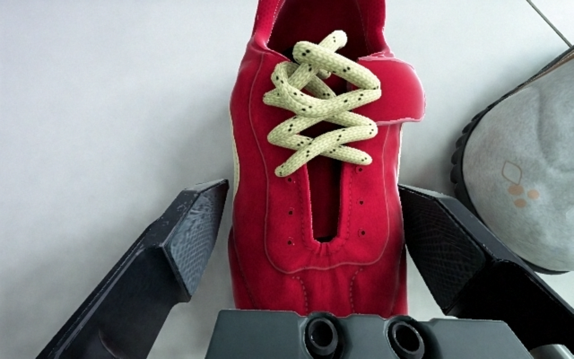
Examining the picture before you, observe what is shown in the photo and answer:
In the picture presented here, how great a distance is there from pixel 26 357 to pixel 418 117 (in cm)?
21.0

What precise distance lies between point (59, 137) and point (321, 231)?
0.563ft

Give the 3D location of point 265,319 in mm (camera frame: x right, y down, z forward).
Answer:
(-3, 17, 25)

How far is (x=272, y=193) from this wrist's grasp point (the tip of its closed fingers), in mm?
39

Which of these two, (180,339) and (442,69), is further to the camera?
(442,69)

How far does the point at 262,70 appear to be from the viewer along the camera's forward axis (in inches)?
2.49

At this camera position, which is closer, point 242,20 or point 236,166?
point 236,166

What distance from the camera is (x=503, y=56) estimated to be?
0.446 ft

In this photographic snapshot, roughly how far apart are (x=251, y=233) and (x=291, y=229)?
0.02 m

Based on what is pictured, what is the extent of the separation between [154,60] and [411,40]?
0.18 meters

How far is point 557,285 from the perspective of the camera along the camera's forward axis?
104 millimetres

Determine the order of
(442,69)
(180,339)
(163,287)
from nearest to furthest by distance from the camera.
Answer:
(163,287) → (180,339) → (442,69)

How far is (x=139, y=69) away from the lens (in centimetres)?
14.0

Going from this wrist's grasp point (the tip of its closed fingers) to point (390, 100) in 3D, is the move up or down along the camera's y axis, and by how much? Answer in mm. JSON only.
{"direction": "up", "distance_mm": 28}

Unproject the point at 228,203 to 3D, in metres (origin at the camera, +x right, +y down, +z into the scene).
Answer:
(-0.034, 0.014, 0.117)

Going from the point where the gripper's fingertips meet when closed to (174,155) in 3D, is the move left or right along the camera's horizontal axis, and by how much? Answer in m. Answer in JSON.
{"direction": "left", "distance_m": 0.080}

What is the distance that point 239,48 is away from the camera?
142 mm

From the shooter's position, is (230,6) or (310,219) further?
(230,6)

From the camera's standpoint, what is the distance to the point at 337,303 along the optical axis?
68 millimetres

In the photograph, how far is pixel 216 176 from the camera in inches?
4.76

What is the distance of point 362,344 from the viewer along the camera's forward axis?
0.075 feet

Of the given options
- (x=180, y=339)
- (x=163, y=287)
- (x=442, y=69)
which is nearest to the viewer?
(x=163, y=287)

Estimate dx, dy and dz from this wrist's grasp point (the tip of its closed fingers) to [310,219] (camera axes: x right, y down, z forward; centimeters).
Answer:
(-0.3, 1.0, -3.7)

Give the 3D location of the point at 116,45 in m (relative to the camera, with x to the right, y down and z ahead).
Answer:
(-0.121, -0.095, 0.145)

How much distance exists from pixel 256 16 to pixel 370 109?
0.178 ft

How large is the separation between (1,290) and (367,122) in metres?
0.20

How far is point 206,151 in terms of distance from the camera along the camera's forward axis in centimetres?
12.5
